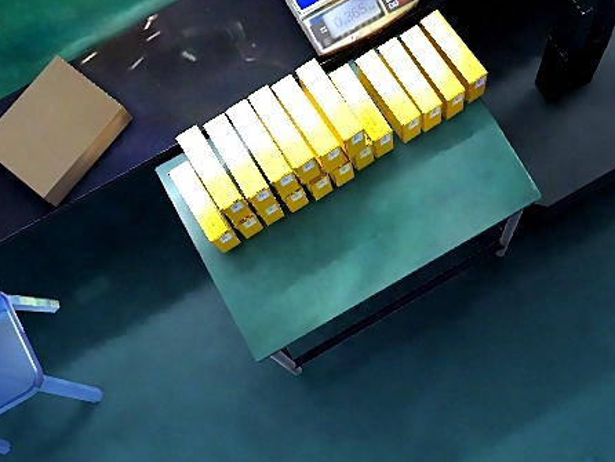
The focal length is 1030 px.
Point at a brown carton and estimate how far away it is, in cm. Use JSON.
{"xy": [50, 156], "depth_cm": 247.7}
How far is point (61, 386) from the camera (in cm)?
290.0
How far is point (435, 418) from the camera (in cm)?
308.6
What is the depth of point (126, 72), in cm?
261.6
